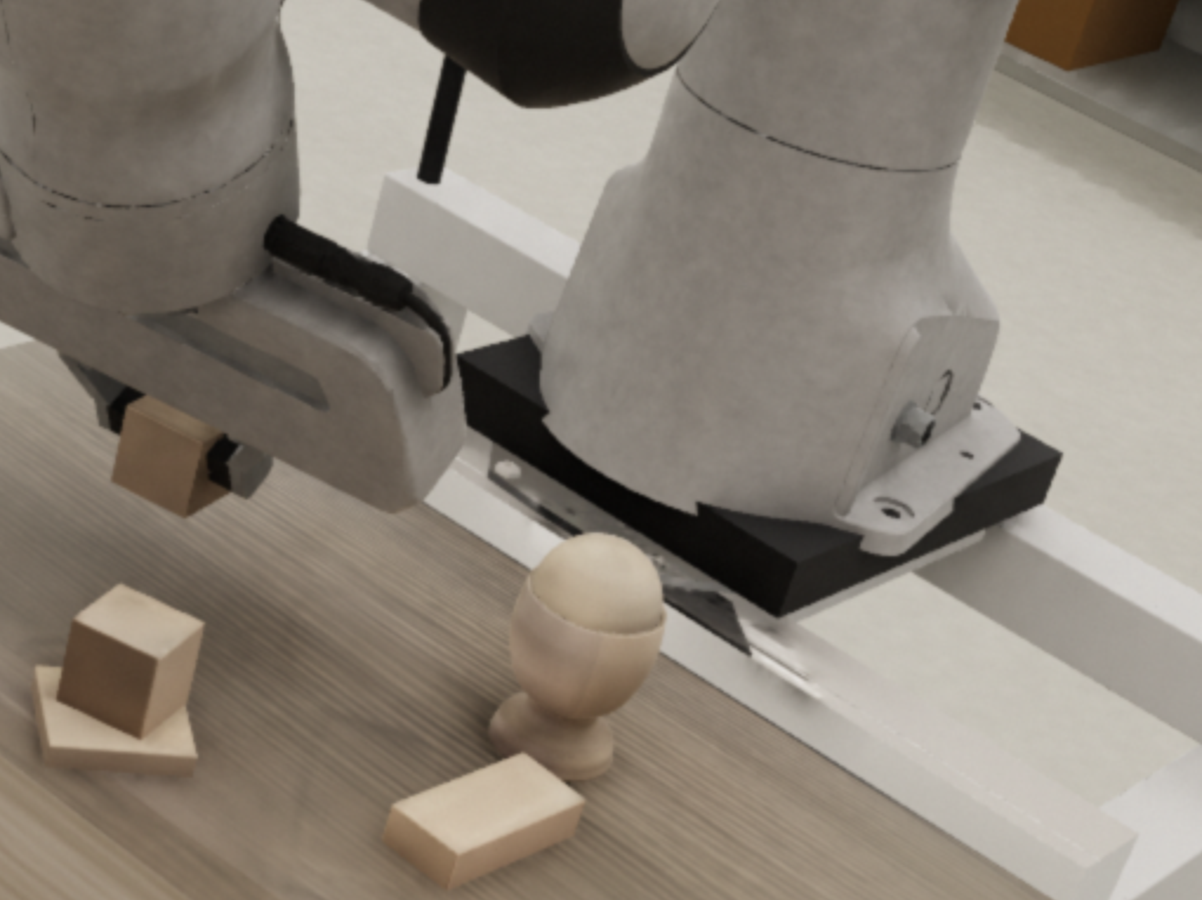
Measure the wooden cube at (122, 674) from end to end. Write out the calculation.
Actual size ~ 4.1 cm
Edges: (101, 720), (157, 600)
Size in pixels = sqrt((157 - 101)**2 + (720 - 600)**2) = 132 px
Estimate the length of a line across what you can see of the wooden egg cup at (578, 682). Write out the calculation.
Actual size ~ 3.9 cm
Edges: (511, 662), (629, 697)
Size in pixels = sqrt((629 - 511)**2 + (697 - 662)**2) = 123 px
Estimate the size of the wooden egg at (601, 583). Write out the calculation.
Actual size ~ 4.0 cm
Edges: (532, 583), (659, 583)
Size in pixels = 659 - 532 = 127 px
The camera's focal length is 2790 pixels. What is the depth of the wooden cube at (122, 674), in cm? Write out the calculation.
Distance from the camera = focal length * actual size / size in pixels = 2790 * 4.1 / 132 = 86.7 cm
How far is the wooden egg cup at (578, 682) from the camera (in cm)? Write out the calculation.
Distance from the camera = focal length * actual size / size in pixels = 2790 * 3.9 / 123 = 88.5 cm
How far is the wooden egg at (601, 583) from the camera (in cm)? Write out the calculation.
Distance from the camera = focal length * actual size / size in pixels = 2790 * 4.0 / 127 = 87.9 cm
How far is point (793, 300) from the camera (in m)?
1.006
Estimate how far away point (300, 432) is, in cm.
85.2
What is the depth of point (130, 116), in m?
0.745
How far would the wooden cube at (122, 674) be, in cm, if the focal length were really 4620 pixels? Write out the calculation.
Distance from the camera = focal length * actual size / size in pixels = 4620 * 4.1 / 132 = 143.5 cm
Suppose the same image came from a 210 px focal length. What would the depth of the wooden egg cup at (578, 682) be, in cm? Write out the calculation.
Distance from the camera = focal length * actual size / size in pixels = 210 * 3.9 / 123 = 6.7 cm
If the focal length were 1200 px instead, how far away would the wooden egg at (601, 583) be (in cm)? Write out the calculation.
Distance from the camera = focal length * actual size / size in pixels = 1200 * 4.0 / 127 = 37.8 cm
